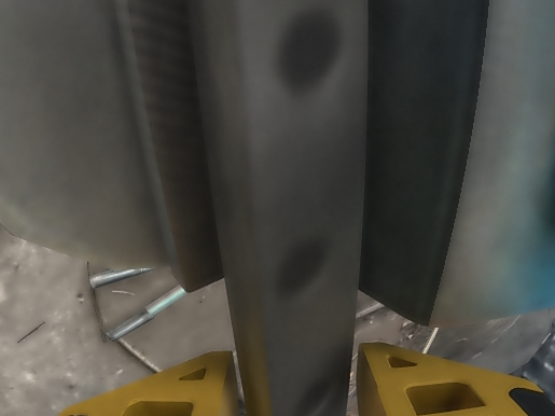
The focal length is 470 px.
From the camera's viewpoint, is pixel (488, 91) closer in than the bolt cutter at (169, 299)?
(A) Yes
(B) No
A
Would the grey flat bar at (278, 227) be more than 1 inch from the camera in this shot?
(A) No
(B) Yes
B
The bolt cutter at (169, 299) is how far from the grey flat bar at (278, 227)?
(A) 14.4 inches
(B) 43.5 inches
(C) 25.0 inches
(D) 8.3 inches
B
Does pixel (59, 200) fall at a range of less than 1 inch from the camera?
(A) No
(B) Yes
A
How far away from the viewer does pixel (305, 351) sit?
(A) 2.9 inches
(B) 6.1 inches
A
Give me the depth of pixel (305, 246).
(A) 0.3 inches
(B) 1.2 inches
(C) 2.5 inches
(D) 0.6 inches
C
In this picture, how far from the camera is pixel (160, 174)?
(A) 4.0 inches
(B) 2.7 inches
B
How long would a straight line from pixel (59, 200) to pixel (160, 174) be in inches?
0.6 inches
